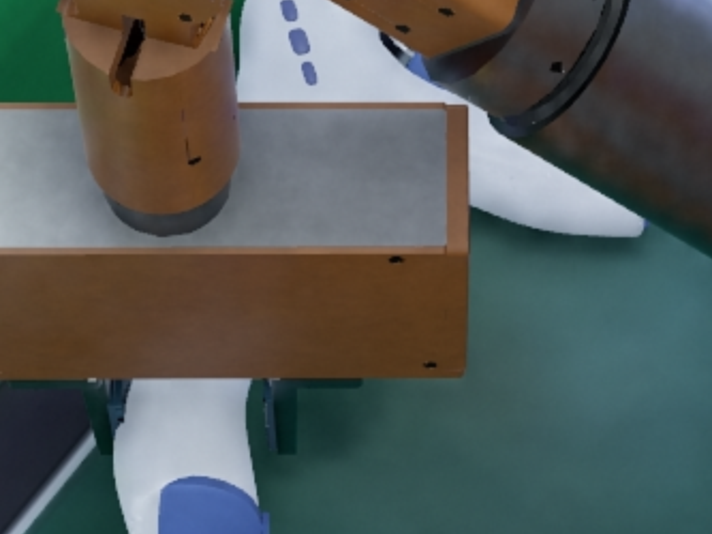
Query: Distance of the spot at pixel column 238, row 105 from the lens, in inches? Tell me briefly.
Result: About 43.4 inches.
Query: Camera distance of the spot at pixel column 148, row 139, in inches? Tell me briefly.
Result: 40.4 inches, roughly.
Query: What is the direct line distance between the spot at pixel column 623, row 180 and the white thermometer at column 187, row 488, in inches? Tell me briefly.
Result: ~8.2 inches
Query: Find the distance between the white thermometer at column 187, row 488 and the camera. (Unit: inches) Tell me briefly.
Result: Close to 46.9 inches.
Query: distance camera the spot at pixel column 221, row 355
(Unit: inches) Tell me briefly.
Result: Looks like 45.3 inches.
